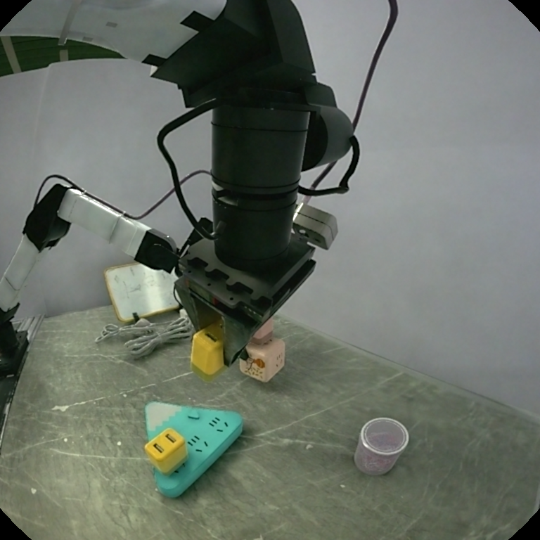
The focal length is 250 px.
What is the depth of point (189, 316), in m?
0.20
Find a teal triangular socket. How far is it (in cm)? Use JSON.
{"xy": [197, 432], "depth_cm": 25.7}
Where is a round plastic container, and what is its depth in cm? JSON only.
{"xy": [377, 465], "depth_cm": 20.4}
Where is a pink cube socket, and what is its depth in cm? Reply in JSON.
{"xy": [271, 354], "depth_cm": 36.9}
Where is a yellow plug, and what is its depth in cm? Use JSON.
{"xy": [204, 345], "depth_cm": 19.1}
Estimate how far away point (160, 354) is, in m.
0.49
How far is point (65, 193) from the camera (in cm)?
31.7
